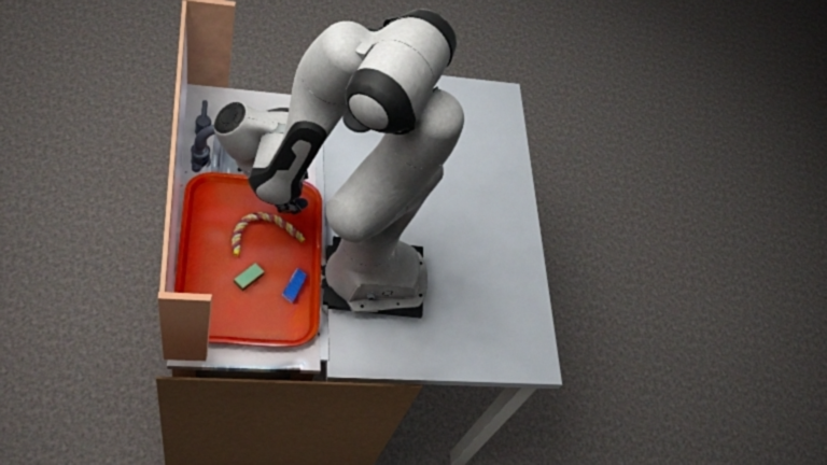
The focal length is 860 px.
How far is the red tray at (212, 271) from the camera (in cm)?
180.4
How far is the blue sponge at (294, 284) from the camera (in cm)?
190.2
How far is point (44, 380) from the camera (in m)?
2.356
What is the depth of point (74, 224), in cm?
261.1
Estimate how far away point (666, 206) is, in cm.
315.4
